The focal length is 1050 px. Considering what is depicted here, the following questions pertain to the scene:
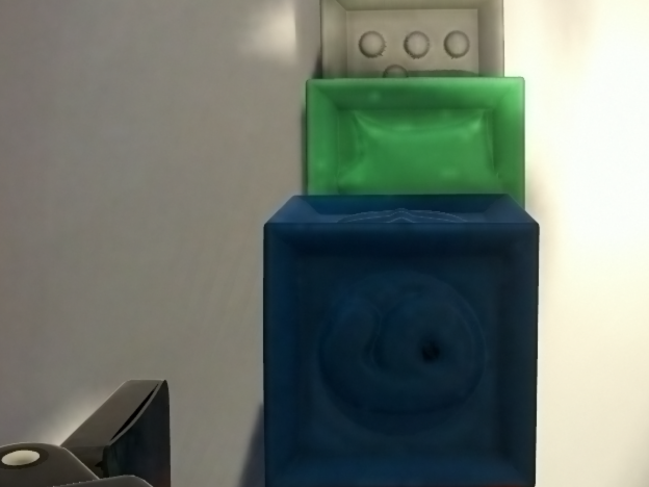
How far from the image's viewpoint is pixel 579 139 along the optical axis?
35.9cm

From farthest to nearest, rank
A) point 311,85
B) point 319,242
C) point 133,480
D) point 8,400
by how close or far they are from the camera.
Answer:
point 8,400
point 311,85
point 319,242
point 133,480

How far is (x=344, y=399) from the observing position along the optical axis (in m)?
0.214

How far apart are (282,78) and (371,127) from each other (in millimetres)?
111

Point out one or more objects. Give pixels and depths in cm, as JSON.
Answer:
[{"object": "dark blue block", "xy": [394, 363], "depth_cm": 21.1}]

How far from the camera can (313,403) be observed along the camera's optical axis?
21.5 cm

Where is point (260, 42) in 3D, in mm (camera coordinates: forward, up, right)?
(362, 69, -22)

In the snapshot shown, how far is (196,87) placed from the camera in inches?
14.38

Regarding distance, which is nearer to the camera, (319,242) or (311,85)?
(319,242)

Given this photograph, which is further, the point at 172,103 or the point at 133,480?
the point at 172,103

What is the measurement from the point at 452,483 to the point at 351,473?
2.0cm

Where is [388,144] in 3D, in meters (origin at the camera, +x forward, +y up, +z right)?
(0.258, 0.024, 0.016)

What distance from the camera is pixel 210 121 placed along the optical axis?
1.203 feet

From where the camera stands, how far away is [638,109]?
1.168ft

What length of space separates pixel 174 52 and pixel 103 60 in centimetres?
2.5

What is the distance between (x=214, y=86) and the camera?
14.37 inches

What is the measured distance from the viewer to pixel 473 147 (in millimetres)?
257

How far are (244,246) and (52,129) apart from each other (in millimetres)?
78
